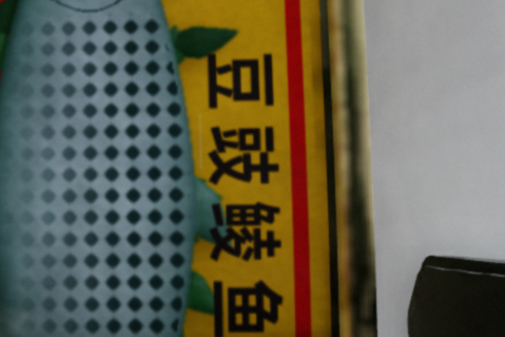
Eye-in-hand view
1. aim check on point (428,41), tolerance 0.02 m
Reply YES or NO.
NO
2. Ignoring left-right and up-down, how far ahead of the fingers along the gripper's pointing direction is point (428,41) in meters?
0.052
